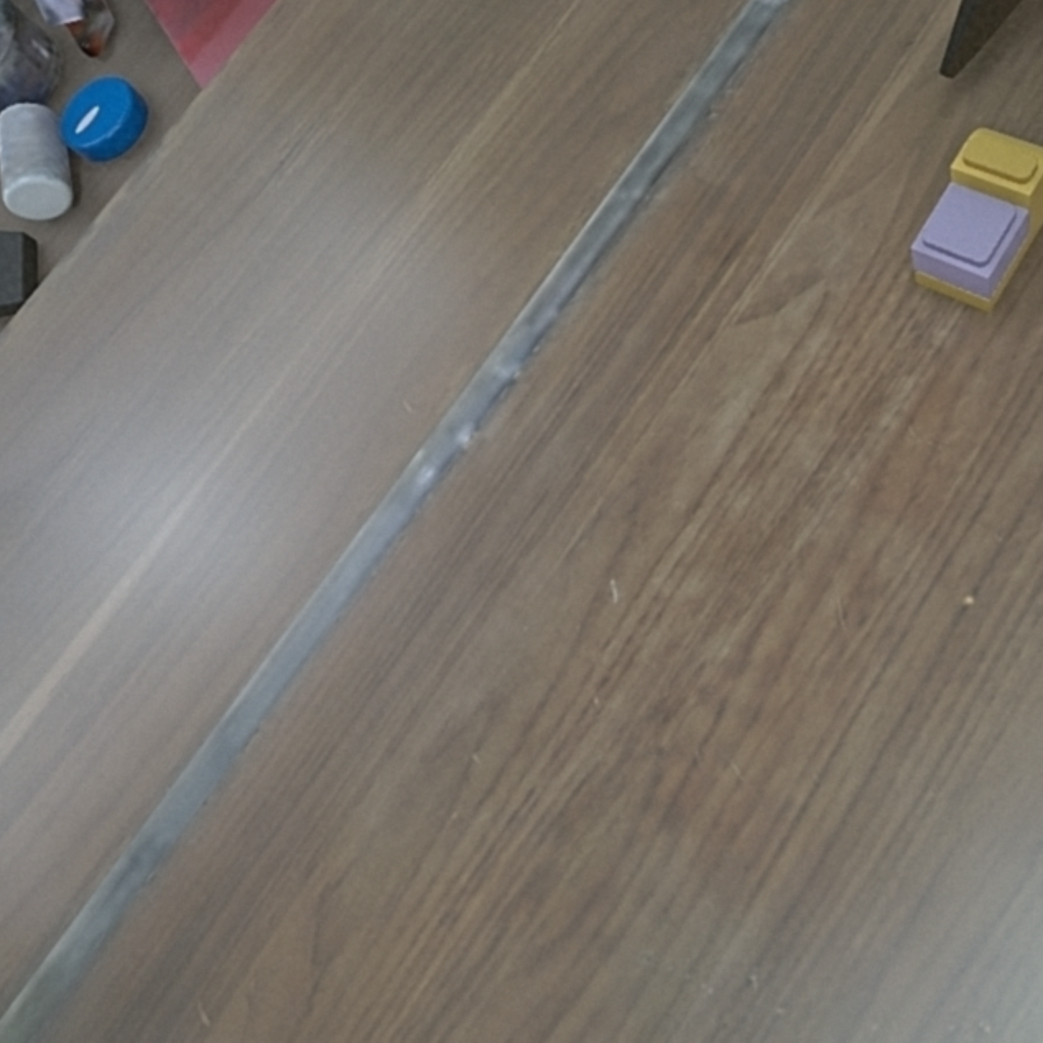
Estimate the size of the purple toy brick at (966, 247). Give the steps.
Actual size ≈ 3.5 cm
Edges: (951, 284), (988, 195)
Size in pixels = √((988 - 951)² + (284 - 195)²) = 96 px
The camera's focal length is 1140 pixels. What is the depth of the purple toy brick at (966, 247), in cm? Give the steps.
Distance from the camera = focal length × actual size / size in pixels = 1140 × 3.5 / 96 = 41.6 cm
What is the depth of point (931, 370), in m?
0.442
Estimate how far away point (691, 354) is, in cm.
47.8
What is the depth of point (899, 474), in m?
0.431
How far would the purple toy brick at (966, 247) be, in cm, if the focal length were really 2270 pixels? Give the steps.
Distance from the camera = focal length × actual size / size in pixels = 2270 × 3.5 / 96 = 82.8 cm
